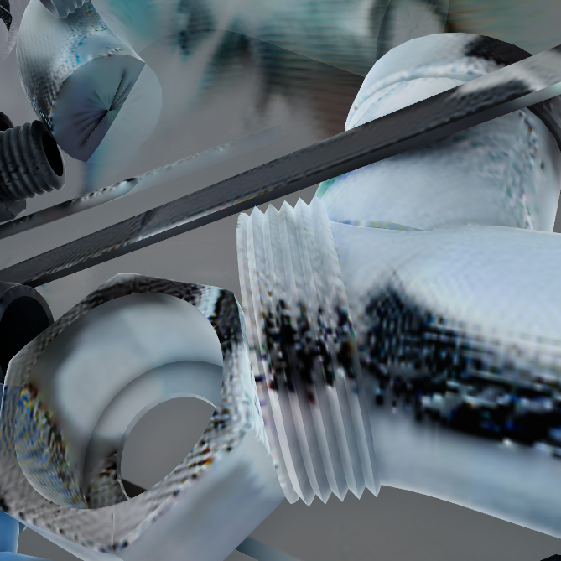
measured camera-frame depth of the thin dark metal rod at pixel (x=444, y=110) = 10.7 cm
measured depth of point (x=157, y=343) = 14.2 cm
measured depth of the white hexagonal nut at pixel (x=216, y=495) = 11.2 cm
